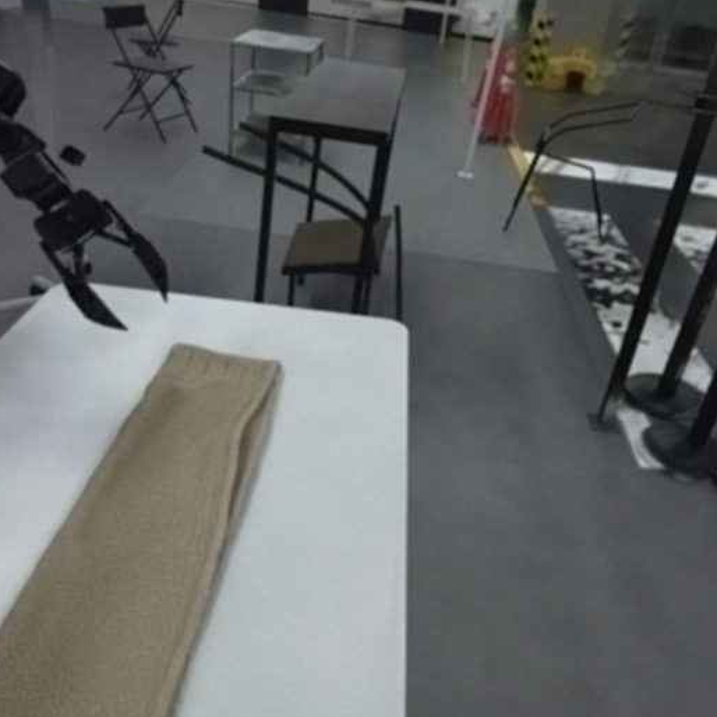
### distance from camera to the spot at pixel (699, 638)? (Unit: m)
1.75 m.

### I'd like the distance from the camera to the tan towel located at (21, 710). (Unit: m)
0.59 m.

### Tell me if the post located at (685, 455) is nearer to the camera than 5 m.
Yep.

